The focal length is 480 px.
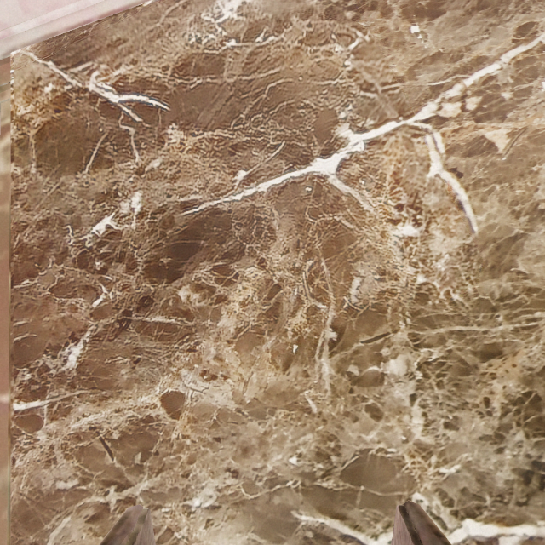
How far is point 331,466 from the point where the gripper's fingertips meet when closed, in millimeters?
173

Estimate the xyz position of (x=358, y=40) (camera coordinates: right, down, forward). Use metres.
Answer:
(0.060, -0.162, 0.331)

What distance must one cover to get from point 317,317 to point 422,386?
0.069 meters

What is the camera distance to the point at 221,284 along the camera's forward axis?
302mm

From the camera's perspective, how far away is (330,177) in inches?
12.03

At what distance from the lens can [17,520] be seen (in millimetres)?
289

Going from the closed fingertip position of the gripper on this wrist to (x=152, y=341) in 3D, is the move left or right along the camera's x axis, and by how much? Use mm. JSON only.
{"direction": "left", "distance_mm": 77}

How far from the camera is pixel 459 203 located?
11.07 inches

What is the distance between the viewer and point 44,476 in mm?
293

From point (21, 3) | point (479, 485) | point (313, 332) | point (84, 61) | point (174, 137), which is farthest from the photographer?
point (21, 3)

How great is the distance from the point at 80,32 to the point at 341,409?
0.366 m

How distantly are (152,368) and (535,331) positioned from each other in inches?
8.67

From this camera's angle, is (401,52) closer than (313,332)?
No

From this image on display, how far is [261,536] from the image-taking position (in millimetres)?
254

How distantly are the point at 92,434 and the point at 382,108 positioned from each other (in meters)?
0.277

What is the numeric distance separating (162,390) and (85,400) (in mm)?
53

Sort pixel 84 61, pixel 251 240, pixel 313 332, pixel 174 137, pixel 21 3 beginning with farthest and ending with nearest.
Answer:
pixel 21 3, pixel 84 61, pixel 174 137, pixel 251 240, pixel 313 332

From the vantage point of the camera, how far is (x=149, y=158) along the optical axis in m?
0.344

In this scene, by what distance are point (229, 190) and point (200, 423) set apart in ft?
0.494

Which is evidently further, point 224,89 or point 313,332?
point 224,89

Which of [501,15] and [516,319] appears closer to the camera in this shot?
[516,319]

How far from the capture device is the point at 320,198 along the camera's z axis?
0.994 ft

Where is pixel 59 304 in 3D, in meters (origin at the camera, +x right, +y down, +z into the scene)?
(-0.146, 0.022, 0.326)

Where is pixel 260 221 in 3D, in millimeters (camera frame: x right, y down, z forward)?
(-8, -33, 308)

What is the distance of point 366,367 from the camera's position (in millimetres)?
267

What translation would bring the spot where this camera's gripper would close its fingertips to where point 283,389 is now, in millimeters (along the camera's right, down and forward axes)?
(6, 16, 179)

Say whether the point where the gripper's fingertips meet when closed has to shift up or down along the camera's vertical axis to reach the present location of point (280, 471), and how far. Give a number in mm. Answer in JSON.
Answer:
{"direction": "down", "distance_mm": 58}
